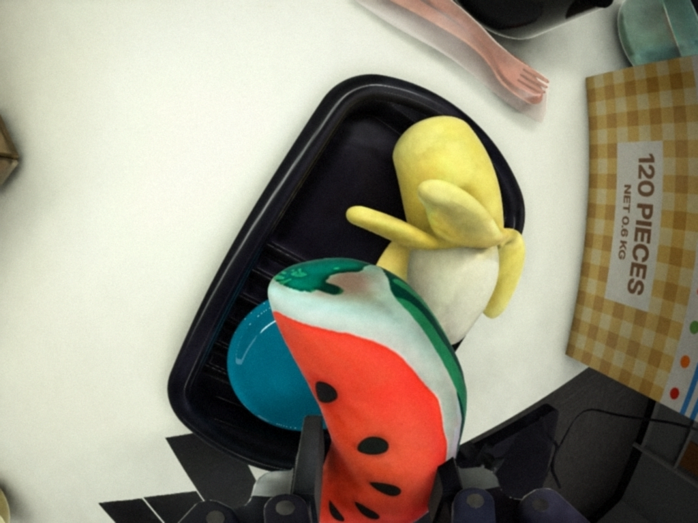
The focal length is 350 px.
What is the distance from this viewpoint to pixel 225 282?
0.166 metres

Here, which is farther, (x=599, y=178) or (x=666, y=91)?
(x=599, y=178)

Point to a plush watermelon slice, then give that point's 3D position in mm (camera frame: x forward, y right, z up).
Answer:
(392, 445), at (86, 12, -51)

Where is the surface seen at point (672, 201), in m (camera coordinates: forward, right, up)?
(0.180, 0.248, 0.046)

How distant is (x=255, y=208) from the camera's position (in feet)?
0.546

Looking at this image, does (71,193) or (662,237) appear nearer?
(71,193)

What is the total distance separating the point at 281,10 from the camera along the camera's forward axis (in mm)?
172

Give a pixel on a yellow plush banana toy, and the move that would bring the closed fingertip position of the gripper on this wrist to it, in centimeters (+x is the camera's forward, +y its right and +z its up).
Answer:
(467, 231), offset (2.6, 4.4, 7.8)

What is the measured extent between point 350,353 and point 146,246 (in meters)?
0.156

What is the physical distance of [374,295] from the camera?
3.41 inches

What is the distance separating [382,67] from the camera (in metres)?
0.196

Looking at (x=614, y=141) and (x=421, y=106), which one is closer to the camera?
(x=421, y=106)

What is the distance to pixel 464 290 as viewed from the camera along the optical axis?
0.539 ft

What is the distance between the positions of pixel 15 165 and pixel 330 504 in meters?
0.253

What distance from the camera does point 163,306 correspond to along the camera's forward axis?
0.611ft

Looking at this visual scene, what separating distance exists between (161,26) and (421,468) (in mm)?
253

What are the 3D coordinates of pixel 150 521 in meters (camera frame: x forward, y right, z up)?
(0.206, -0.173, -0.228)

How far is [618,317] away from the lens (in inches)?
9.23

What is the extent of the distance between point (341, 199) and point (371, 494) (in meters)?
0.156
